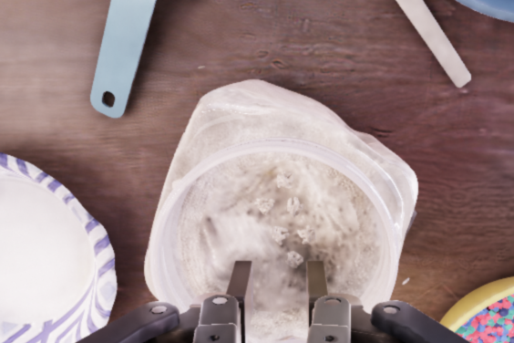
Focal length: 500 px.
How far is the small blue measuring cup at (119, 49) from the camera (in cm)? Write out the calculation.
Actual span ≈ 2.3 cm
Opposite edges: (101, 44), (141, 56)
Apparent span = √((141 − 101)² + (56 − 44)²) = 42 px
Depth = focal length × actual span ÷ apparent span = 500 × 2.3 ÷ 42 = 27.4 cm
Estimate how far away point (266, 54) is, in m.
0.30
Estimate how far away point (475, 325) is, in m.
0.32
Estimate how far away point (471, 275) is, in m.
0.34
